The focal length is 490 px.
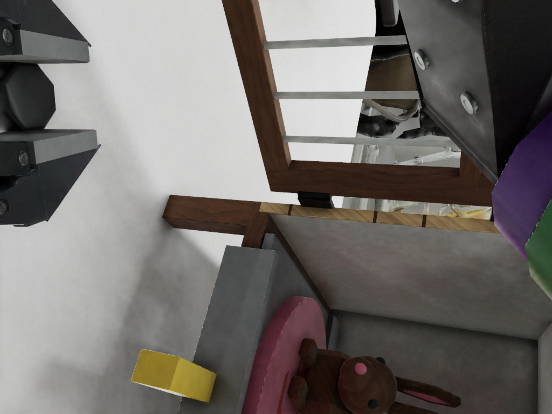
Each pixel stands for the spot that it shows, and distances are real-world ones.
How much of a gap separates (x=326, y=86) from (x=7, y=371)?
0.45 meters

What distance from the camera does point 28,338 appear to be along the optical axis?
187 millimetres

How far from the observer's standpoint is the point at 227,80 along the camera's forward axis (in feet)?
1.06

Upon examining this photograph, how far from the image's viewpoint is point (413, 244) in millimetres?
240

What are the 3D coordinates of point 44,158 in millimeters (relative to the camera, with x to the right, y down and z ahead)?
(-63, -13, 134)

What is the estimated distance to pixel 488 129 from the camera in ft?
0.25

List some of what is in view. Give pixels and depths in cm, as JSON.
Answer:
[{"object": "rabbit", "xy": [356, 390], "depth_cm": 23.8}]

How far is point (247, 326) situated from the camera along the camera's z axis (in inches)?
8.54

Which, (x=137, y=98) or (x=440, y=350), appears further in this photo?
(x=440, y=350)

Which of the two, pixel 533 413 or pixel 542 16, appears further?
pixel 533 413

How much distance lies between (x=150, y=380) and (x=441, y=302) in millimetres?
201

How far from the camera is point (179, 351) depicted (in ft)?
0.96

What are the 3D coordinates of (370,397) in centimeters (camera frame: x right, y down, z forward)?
(4.6, 9.2, 23.7)

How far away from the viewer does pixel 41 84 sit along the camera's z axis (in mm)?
160

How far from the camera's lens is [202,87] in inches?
11.63

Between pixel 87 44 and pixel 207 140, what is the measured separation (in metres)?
0.15

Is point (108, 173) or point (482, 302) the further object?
point (482, 302)

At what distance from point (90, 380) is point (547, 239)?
0.21 metres
